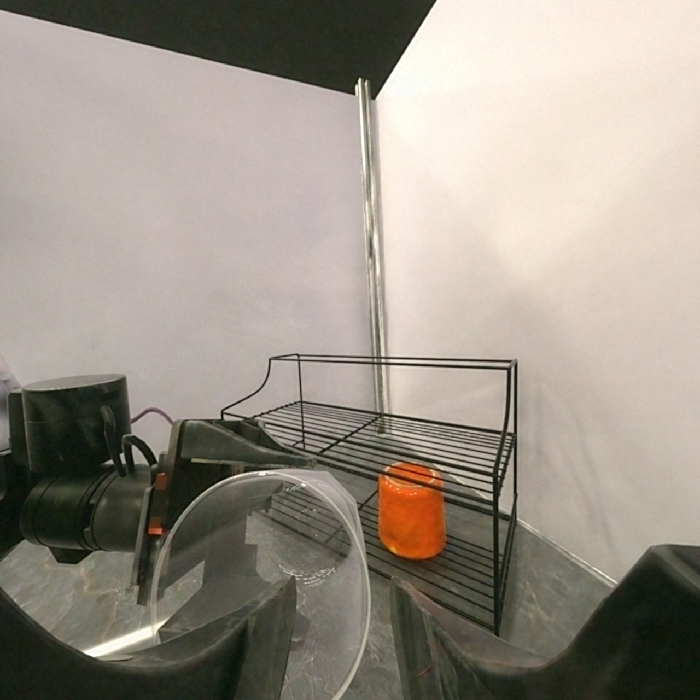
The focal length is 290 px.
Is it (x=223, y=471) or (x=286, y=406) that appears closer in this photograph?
(x=223, y=471)

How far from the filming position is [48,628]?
12.14 inches

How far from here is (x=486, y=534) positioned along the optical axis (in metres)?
0.41

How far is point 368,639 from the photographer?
0.28 m

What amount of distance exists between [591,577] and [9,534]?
1.825ft

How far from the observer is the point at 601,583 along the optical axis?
33.2 centimetres

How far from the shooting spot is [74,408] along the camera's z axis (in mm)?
191

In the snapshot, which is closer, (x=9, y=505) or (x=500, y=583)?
(x=9, y=505)

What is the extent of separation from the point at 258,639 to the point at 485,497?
55.7 centimetres

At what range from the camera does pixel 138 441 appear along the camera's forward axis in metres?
0.18

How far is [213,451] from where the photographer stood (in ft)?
0.55

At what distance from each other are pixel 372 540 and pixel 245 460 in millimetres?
340

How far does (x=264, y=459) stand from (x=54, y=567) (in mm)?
479

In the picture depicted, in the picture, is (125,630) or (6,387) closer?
(6,387)

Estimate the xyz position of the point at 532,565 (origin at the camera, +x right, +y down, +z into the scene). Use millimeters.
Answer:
(228, 268, 360)

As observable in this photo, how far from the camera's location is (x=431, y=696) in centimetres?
6.5

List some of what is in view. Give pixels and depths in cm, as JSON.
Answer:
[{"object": "black wire rack", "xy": [497, 591], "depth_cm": 26.5}]

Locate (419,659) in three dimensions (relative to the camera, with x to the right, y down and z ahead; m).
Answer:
(0.018, 0.080, 0.075)
